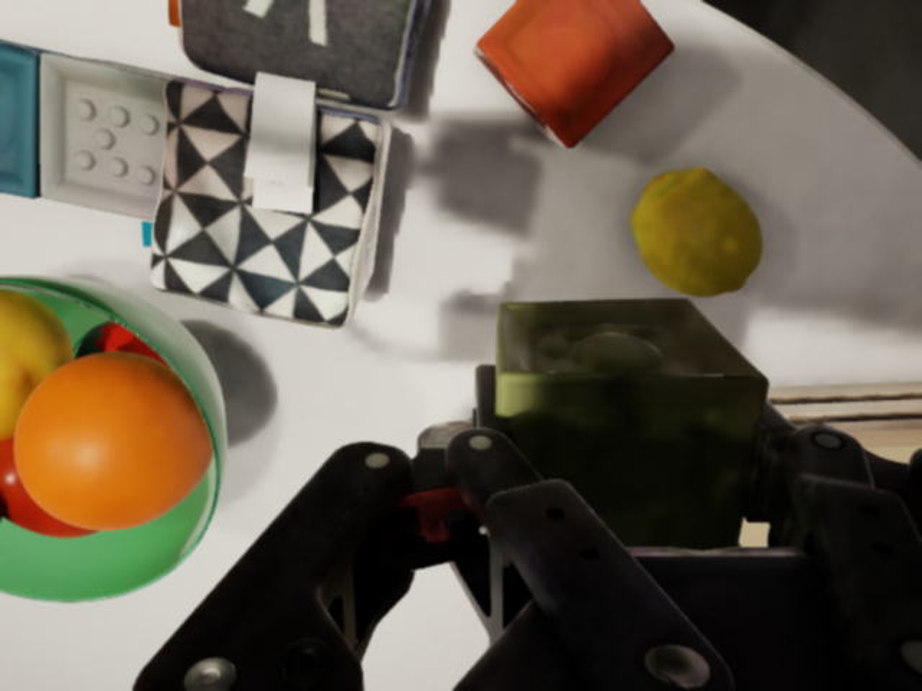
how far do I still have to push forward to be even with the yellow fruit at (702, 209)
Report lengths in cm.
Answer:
12.3 cm.
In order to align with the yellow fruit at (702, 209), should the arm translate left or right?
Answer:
Right.
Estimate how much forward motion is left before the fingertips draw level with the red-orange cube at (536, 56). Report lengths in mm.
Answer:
120 mm.
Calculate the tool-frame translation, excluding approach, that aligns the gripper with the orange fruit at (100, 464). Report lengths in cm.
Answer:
16.3 cm left and 5.0 cm down.
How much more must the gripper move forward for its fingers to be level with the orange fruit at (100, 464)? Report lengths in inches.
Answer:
2.0 in.
